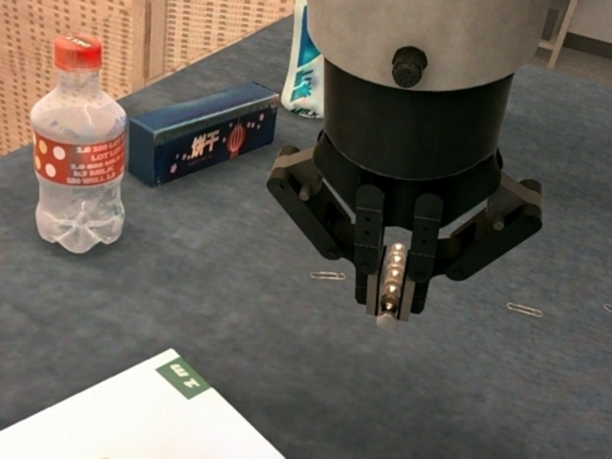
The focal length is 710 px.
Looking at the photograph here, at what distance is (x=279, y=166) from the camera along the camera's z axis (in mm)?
334

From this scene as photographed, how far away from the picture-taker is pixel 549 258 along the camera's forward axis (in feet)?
2.033

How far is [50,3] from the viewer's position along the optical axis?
131.1 cm

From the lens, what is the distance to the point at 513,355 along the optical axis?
1.647ft

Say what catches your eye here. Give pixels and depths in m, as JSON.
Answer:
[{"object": "clear bottle", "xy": [93, 173], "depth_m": 0.480}, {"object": "dark blue box", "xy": [209, 125], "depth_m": 0.634}]

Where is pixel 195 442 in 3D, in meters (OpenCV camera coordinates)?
(-0.057, 0.110, 0.365)

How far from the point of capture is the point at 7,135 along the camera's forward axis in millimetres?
1527

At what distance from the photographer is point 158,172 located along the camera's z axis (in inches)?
24.00

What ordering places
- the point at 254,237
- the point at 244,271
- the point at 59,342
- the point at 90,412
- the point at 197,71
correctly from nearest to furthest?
the point at 90,412 < the point at 59,342 < the point at 244,271 < the point at 254,237 < the point at 197,71

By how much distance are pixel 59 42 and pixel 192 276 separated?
7.27 inches

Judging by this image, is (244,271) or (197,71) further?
(197,71)

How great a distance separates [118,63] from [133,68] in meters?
0.037

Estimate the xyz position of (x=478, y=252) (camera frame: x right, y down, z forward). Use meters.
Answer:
(0.082, 0.011, 0.334)

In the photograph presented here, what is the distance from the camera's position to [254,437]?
373 millimetres

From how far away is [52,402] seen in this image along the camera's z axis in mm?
404

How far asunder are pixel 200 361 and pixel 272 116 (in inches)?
12.70

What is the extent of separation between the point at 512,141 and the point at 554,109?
15.3 cm

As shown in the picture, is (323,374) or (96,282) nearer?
(323,374)
